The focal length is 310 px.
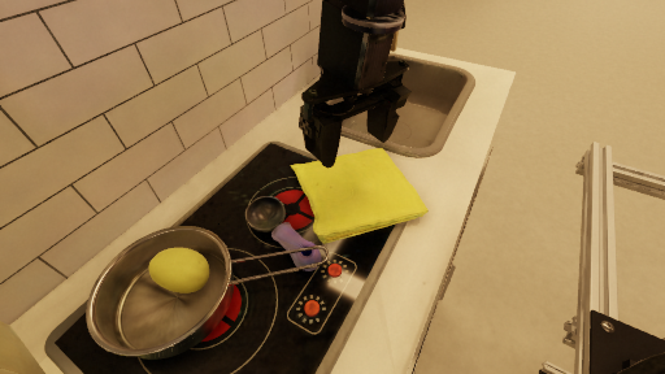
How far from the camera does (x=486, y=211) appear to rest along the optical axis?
3.823ft

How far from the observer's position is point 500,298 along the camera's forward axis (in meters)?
0.94

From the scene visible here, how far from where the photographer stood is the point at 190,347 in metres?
0.22

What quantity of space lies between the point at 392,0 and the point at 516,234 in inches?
44.53

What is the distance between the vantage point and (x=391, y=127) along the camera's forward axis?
273 millimetres

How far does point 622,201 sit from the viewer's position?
1180mm

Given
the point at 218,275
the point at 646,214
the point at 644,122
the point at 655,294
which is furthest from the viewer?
the point at 644,122

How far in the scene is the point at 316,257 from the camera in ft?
0.83

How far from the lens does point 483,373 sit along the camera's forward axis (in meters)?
0.80

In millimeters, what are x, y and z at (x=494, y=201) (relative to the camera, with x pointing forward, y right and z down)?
(1195, 623, 58)

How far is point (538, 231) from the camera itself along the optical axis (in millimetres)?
1097

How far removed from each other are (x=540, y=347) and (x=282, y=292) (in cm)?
91.7

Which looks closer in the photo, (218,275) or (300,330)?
(300,330)

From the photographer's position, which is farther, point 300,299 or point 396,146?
point 396,146

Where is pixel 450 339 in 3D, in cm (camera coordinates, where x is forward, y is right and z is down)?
(86.0, 32.6, 42.4)

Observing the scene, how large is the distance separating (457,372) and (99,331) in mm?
861

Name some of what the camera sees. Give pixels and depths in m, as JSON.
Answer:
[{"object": "yellow potato", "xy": [190, 268], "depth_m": 0.233}, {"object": "silver metal pot", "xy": [150, 312], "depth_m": 0.241}, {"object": "yellow cloth", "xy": [342, 188], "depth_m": 0.320}]

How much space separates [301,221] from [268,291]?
7.4cm
